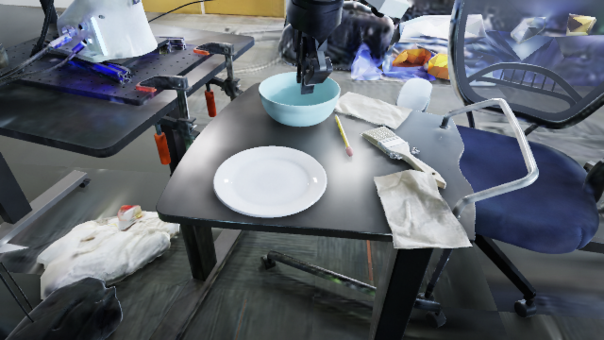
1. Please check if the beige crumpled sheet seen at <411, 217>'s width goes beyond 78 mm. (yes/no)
yes
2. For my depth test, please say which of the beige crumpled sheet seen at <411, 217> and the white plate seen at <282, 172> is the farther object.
the white plate
